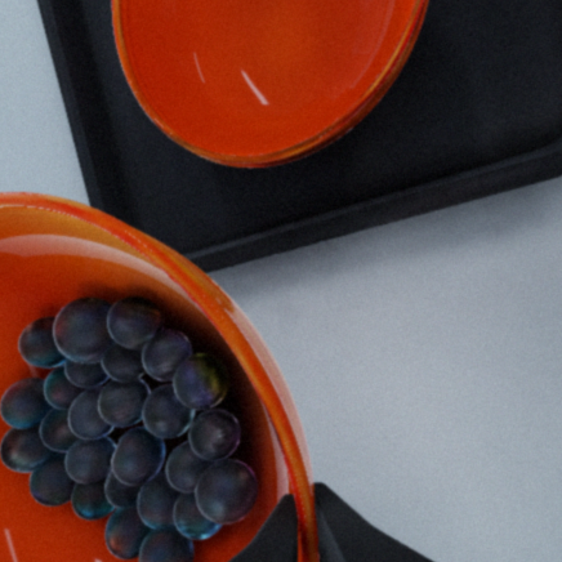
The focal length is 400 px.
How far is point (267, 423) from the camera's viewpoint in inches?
4.88

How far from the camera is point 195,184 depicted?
273 millimetres

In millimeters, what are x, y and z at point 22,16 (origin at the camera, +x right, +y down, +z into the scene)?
(-198, -203, 314)

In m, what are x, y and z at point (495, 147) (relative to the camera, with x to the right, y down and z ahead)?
(0.112, -0.070, 0.210)

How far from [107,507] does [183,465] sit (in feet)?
0.142

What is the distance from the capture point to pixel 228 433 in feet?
0.411

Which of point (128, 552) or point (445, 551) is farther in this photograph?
point (445, 551)

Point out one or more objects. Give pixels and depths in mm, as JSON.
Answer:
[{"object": "dark round berry", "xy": [218, 496], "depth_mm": 117}]

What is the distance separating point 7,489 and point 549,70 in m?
0.304

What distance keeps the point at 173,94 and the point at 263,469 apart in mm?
196

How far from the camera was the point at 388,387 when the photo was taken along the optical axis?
24.4cm

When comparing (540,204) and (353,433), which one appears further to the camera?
(353,433)

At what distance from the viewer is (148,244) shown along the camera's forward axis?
0.083 m

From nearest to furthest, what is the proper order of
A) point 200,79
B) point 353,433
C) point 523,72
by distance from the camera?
point 523,72, point 200,79, point 353,433

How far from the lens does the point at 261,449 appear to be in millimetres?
129

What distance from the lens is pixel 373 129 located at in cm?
23.0

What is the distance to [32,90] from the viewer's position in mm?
318
